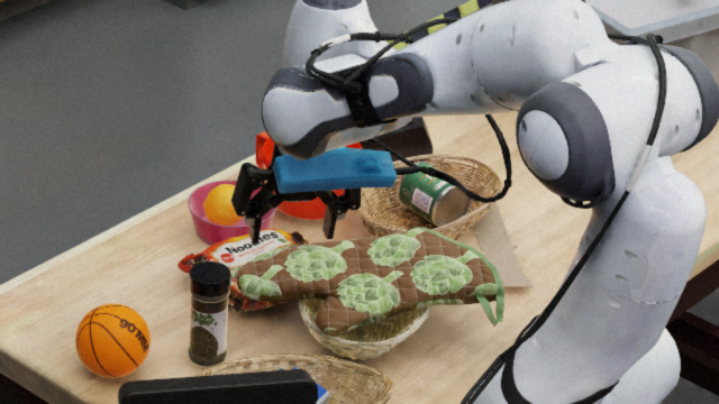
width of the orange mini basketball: 0.09 meters
